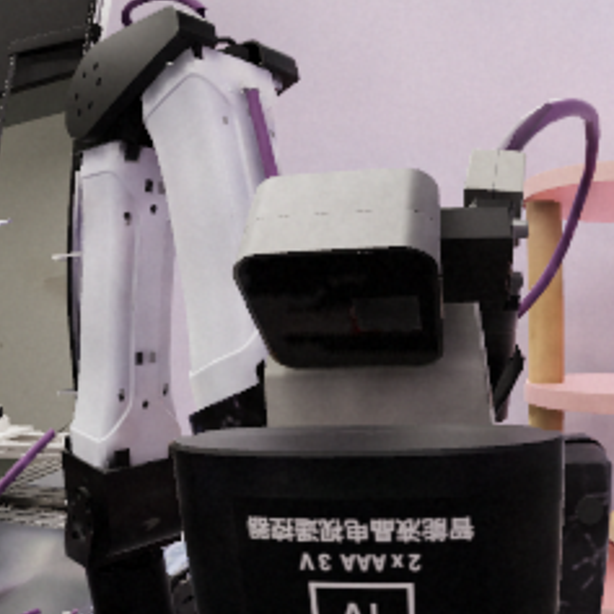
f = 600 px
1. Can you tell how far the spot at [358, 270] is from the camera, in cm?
11.6 centimetres.
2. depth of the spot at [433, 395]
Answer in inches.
5.5 inches.
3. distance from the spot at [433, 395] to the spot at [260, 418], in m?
0.118 metres.
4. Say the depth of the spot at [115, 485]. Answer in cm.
34.2 centimetres.
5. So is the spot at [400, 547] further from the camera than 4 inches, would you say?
No.
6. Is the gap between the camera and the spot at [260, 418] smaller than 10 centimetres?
No.
